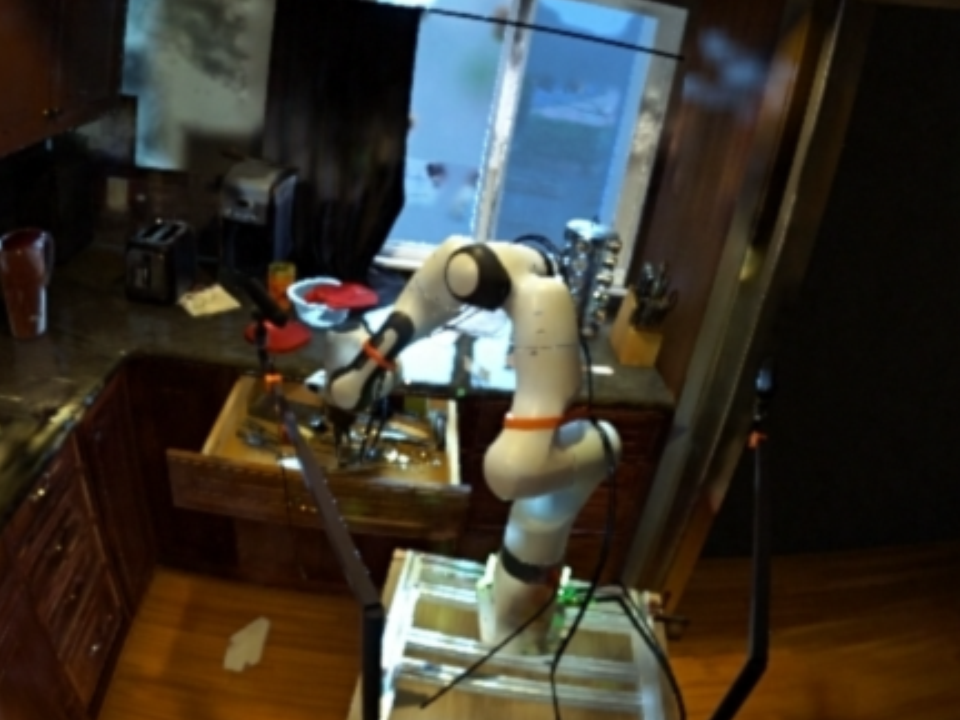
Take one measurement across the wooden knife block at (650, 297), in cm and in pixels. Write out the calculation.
True size ≈ 32.9 cm
Edges: (626, 364), (664, 260)
Size in the image = sqrt((664 - 626)^2 + (364 - 260)^2) = 111 px
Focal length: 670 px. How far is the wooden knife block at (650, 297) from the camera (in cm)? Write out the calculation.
Depth = focal length * true size / size in the image = 670 * 32.9 / 111 = 198.6 cm
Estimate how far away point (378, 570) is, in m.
1.914
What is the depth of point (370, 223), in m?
2.014
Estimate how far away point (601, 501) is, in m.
1.914
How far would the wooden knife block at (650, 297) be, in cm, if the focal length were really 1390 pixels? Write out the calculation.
Depth = focal length * true size / size in the image = 1390 * 32.9 / 111 = 412.0 cm
